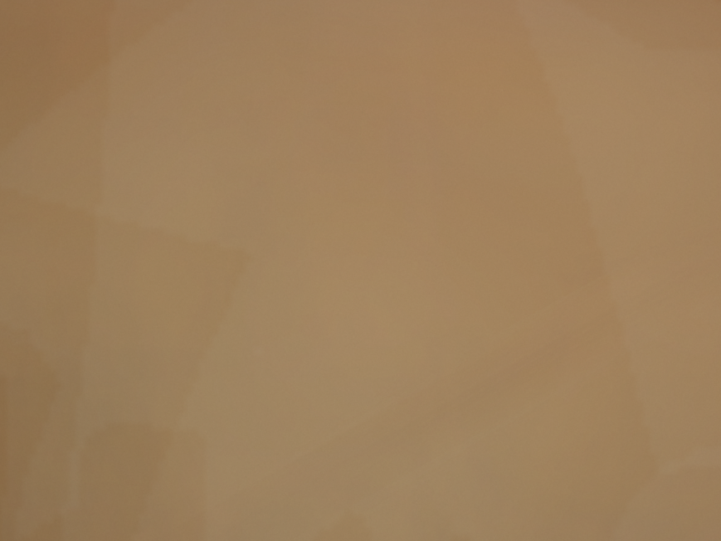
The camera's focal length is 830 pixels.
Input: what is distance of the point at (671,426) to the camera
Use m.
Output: It's about 0.263 m away.
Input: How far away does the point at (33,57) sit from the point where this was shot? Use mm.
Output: Estimated at 320 mm.
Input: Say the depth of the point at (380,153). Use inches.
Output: Maybe 12.4 in.
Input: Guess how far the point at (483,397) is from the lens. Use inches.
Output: I'd estimate 10.3 in.
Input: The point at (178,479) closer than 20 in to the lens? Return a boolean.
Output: true
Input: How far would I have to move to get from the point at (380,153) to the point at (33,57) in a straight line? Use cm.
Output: approx 13.8 cm
